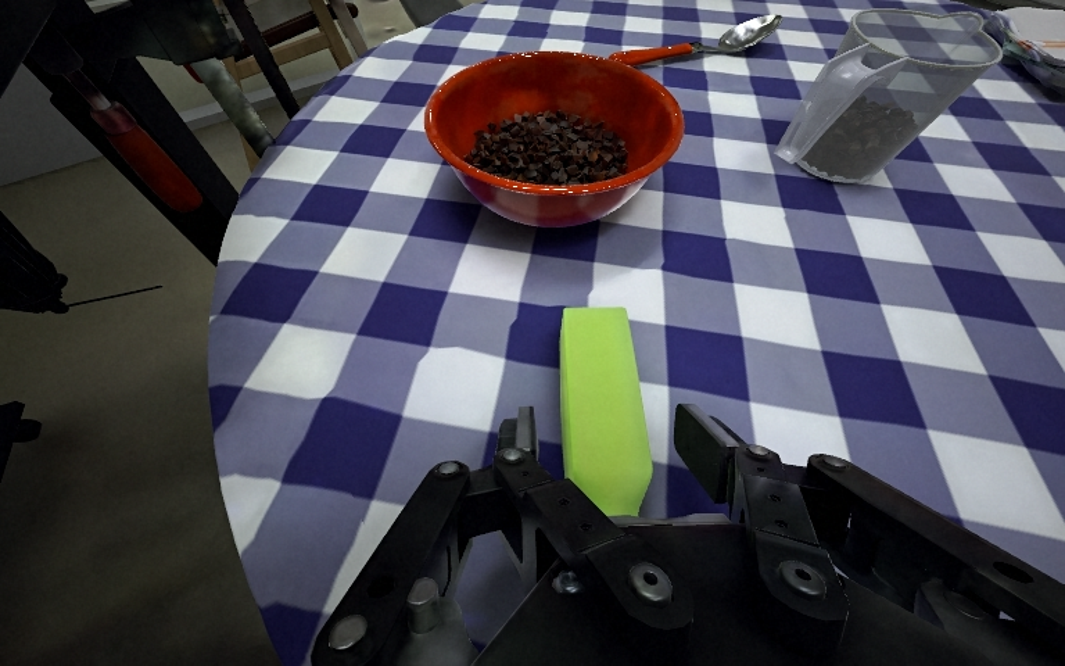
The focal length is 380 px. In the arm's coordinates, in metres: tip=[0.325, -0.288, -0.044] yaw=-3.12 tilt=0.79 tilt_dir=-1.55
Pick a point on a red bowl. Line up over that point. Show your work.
Red bowl: pixel (592, 85)
Where the gripper would land: (594, 438)
Offset right in the picture ≈ 0.021 m
Offset up in the picture ≈ 0.258 m
Picture right, in the arm's axes = (cos(yaw), sin(yaw)) = (cos(-3.12), sin(-3.12)) = (-1.000, -0.022)
Picture up, in the arm's axes = (-sin(yaw), cos(yaw)) = (0.022, -1.000)
Move = offset right · picture right + offset up · picture up = 0.021 · (-1.000, -0.022) + 0.258 · (0.022, -1.000) = (-0.015, -0.258) m
New position = tip + move = (0.325, -0.288) + (-0.015, -0.258) = (0.310, -0.546) m
Distance to move = √((-0.015)² + (-0.258)²) = 0.258 m
Already lined up (within 0.02 m)? 0.258 ≥ 0.02, so no
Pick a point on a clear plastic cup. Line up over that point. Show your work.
Clear plastic cup: pixel (857, 129)
Where the gripper would land: (594, 438)
Offset right in the picture ≈ 0.193 m
Offset up in the picture ≈ 0.196 m
Picture right, in the arm's axes = (cos(yaw), sin(yaw)) = (cos(-3.12), sin(-3.12)) = (-1.000, -0.022)
Picture up, in the arm's axes = (-sin(yaw), cos(yaw)) = (0.022, -1.000)
Move = offset right · picture right + offset up · picture up = 0.193 · (-1.000, -0.022) + 0.196 · (0.022, -1.000) = (-0.189, -0.200) m
New position = tip + move = (0.325, -0.288) + (-0.189, -0.200) = (0.136, -0.488) m
Distance to move = √((-0.189)² + (-0.200)²) = 0.275 m
Already lined up (within 0.02 m)? 0.275 ≥ 0.02, so no
